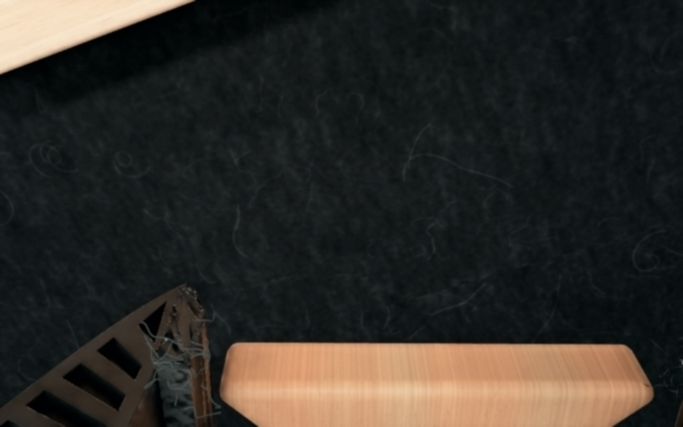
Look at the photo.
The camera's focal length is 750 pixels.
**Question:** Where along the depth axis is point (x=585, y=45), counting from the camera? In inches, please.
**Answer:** 4.5 in

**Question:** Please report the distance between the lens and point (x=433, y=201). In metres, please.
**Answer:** 0.125 m

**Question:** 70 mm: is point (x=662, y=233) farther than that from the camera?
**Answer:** Yes

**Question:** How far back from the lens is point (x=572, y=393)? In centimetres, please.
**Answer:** 7.7 cm

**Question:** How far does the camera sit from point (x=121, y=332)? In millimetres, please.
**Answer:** 70 mm

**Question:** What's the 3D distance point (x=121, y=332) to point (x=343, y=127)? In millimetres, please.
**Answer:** 58 mm

